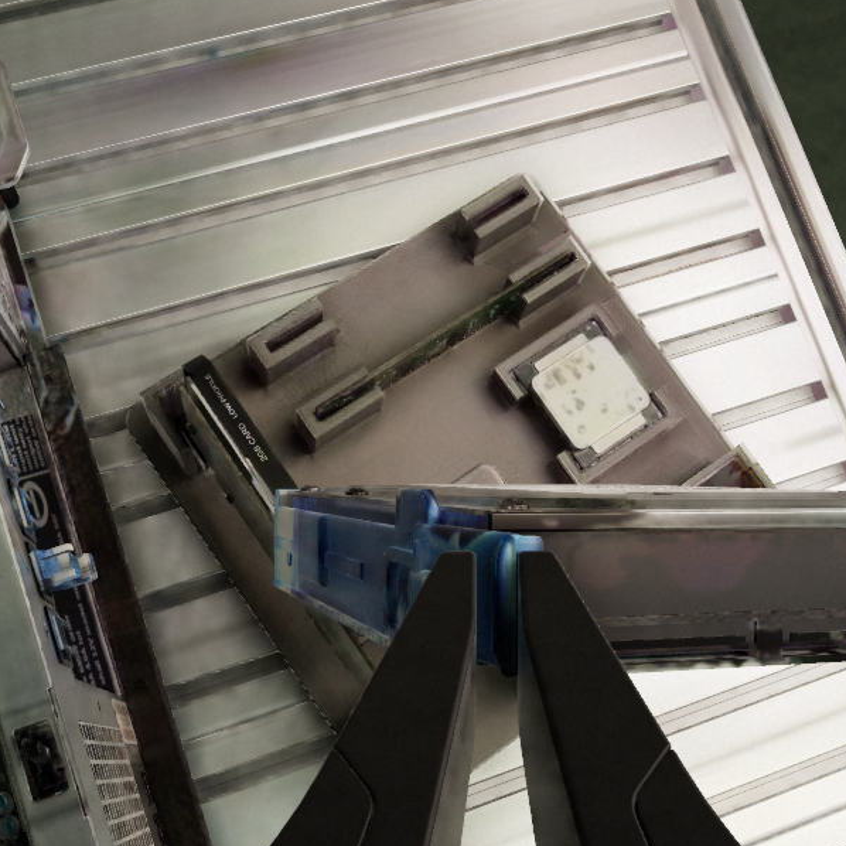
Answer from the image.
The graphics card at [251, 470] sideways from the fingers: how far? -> 8.3cm to the left.
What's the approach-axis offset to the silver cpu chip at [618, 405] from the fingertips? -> Approx. 32.1cm.
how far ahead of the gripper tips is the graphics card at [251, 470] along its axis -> Approx. 23.4cm.
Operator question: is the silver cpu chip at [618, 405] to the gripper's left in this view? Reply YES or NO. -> NO.
